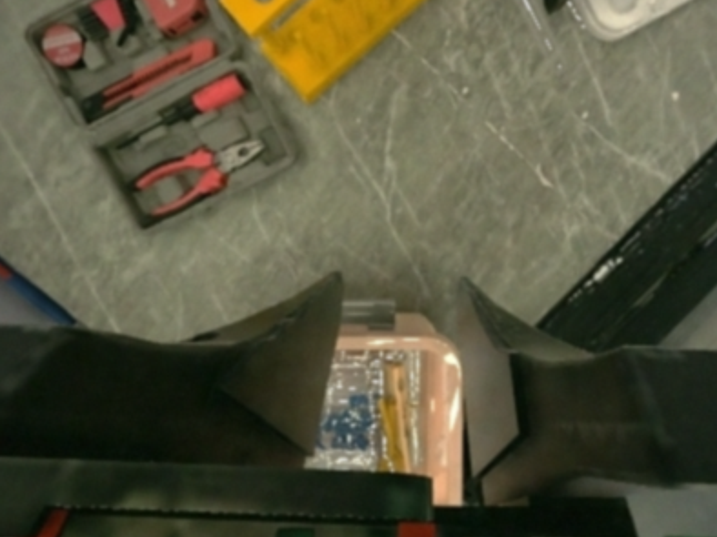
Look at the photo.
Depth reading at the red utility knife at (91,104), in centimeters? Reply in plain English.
The camera is 42.0cm from the red utility knife at (91,104).
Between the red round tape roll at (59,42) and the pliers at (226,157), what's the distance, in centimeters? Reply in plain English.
Close to 21.1cm.
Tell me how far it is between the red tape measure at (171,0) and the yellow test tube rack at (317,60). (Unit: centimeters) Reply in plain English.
Roughly 16.3cm in a straight line.
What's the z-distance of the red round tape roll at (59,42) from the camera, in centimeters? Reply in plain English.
I'd say 41.7cm.
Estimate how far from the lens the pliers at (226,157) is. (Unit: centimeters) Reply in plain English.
Maybe 40.2cm.
